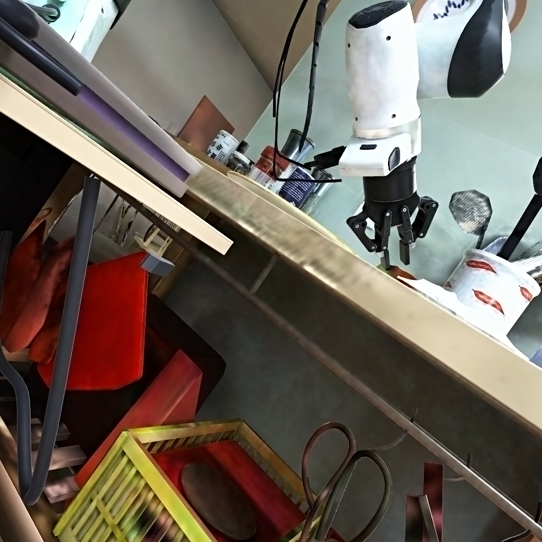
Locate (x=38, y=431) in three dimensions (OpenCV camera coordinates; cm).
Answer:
(-41.7, 28.7, 73.8)

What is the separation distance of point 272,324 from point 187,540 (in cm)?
57.7

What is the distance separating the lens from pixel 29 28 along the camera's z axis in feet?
0.689

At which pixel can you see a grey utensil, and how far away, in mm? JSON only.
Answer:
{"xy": [467, 209], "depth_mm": 735}

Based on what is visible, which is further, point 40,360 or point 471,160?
point 471,160

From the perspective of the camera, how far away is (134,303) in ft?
1.952

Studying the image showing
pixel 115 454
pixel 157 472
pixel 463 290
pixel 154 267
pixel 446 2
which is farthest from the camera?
pixel 446 2

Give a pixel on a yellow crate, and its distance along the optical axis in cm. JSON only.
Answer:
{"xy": [147, 497], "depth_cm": 53.4}

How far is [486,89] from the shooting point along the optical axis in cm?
52.2

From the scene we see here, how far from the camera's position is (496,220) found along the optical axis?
883 mm

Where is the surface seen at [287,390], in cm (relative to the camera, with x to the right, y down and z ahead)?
(3.8, 28.4, 97.4)

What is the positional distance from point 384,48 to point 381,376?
0.653 metres

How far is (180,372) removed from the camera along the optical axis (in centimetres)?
65.7

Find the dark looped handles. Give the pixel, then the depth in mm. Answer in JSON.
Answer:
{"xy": [342, 482], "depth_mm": 407}

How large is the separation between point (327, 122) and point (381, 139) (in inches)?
25.88

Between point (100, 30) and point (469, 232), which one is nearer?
point (100, 30)

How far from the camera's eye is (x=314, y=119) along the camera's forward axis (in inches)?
45.23

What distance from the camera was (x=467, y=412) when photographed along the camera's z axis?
2.656 ft

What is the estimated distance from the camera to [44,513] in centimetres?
59.7

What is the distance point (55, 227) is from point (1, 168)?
20.02 inches
